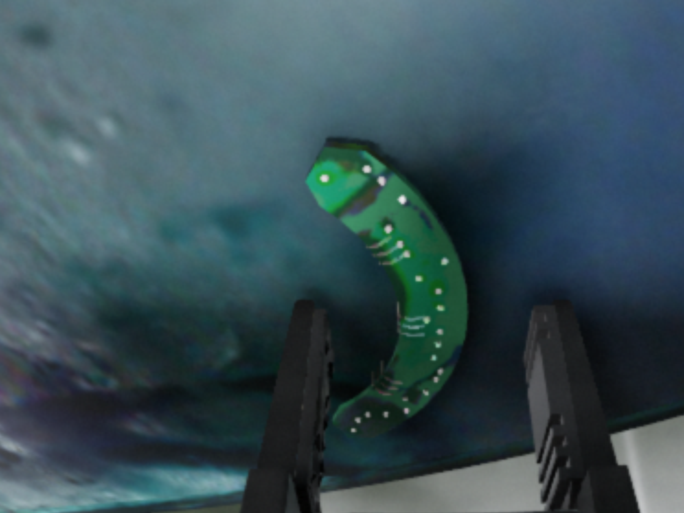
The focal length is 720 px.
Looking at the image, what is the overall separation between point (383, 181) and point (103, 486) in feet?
0.491

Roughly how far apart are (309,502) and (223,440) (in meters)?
0.076

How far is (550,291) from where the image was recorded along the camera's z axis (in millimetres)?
133

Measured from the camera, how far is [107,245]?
13.4 cm

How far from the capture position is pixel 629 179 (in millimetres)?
113

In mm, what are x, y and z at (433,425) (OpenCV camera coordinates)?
(21, 40, 167)

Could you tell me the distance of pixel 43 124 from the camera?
0.377 feet

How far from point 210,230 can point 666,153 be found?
8.0 cm

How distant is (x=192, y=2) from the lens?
98 millimetres

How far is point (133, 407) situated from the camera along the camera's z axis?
17.3 centimetres

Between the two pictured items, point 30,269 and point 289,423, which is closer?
point 289,423

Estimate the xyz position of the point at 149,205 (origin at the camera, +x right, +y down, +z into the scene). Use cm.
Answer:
(-3.4, -0.9, 12.6)

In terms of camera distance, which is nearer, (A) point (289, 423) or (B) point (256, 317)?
(A) point (289, 423)

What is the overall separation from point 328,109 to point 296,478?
56 millimetres

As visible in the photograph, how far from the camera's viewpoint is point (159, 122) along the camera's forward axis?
0.371 ft

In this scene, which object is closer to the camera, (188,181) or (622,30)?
(622,30)

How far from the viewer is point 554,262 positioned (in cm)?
12.7
